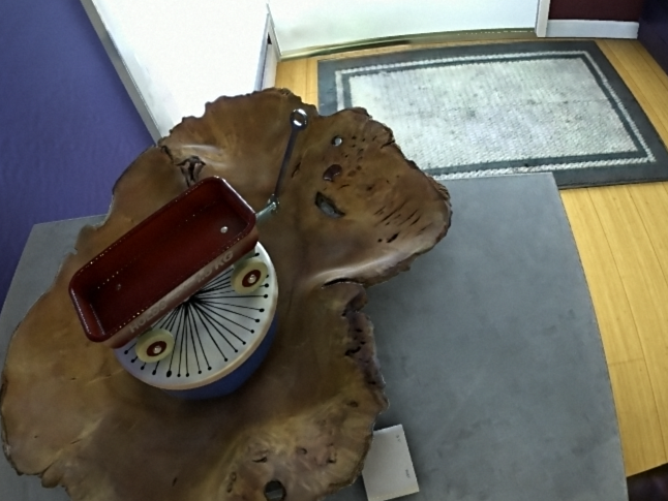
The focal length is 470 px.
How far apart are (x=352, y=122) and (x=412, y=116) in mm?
1230

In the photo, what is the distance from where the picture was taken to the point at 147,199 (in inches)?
12.44

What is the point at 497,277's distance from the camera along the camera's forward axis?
282 millimetres

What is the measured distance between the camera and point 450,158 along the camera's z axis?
4.383 ft

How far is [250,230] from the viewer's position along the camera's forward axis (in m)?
0.216

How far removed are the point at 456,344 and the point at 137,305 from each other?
17.6 centimetres

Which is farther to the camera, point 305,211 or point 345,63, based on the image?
point 345,63

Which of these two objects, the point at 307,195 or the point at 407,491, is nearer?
the point at 407,491

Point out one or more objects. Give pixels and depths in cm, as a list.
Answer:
- white small adapter (396,480): 21.7 cm
- red toy wagon (196,222): 24.6 cm

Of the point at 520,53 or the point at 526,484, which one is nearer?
the point at 526,484

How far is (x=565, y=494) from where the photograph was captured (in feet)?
0.672

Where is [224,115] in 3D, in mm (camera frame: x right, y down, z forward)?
(-83, -104, 345)

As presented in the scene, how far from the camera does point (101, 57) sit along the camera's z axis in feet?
1.822

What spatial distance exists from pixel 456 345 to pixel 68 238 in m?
0.318

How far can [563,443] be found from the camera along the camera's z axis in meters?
0.220

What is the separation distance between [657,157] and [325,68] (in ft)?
3.949

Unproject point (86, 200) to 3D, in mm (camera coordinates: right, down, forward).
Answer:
(-302, -61, 521)

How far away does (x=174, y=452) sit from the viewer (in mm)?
225
